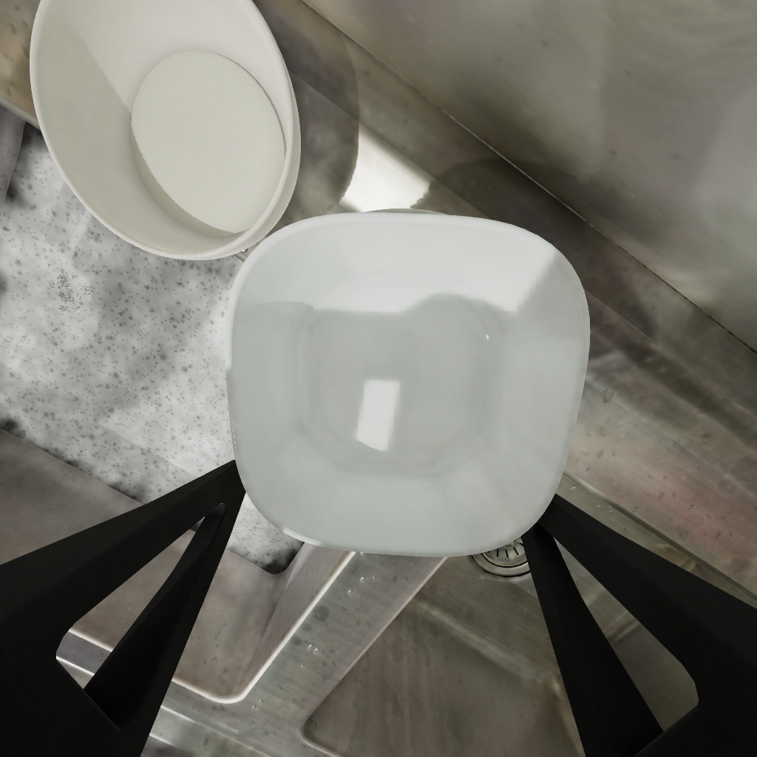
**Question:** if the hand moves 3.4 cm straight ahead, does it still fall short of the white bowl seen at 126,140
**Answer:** yes

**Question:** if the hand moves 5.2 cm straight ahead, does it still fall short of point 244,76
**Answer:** yes

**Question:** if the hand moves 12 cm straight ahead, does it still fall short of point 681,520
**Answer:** no

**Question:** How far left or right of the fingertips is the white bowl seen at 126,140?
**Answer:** 11.2 cm to the left

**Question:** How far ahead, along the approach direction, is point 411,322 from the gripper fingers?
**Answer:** 1.2 cm

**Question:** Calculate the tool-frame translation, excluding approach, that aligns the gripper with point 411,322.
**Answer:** 0.9 cm to the right / 5.6 cm up

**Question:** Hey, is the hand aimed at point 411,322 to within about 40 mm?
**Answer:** no

